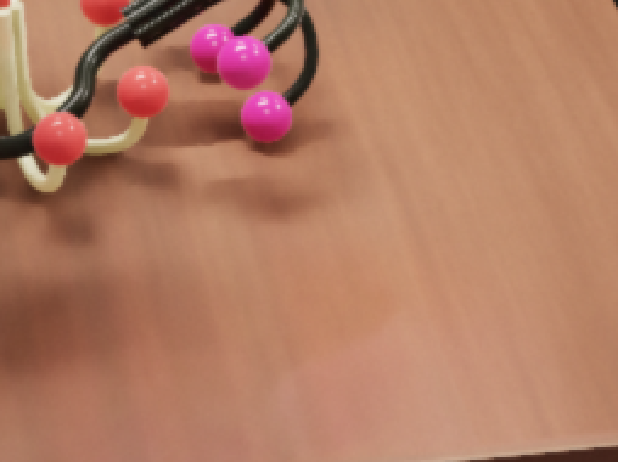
How much distance separates the camera from the black hook at pixel x=266, y=125 in metres? Round it.

0.98

Of point x=113, y=37 and point x=164, y=455, which one is farther from the camera?

point x=113, y=37

Give me the range from the camera to point x=509, y=115. (Unit: metres) Round it.

1.01

How far off is point x=83, y=188 from whoever took this picture in metres? Round it.

0.97

Looking at this photo, what's the depth of point x=332, y=147 in metres? Round it.

0.99

Any idea how far point x=139, y=83 is from the black hook at pixel x=266, y=125 in metres? Round it.

0.06

How far from point x=509, y=115 is point x=120, y=266 in metres? Round it.

0.18

